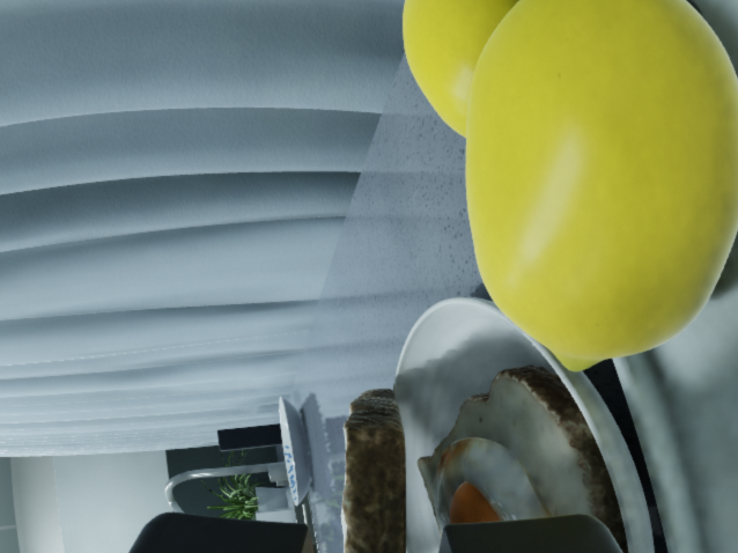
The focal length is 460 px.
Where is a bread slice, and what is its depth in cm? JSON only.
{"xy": [361, 511], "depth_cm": 12.0}
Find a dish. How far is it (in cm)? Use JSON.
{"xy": [302, 471], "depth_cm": 88.1}
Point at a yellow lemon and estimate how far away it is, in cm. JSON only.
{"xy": [646, 189], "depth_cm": 6.0}
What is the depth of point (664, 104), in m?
0.055
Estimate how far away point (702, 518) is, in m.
0.094
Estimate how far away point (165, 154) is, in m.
0.334
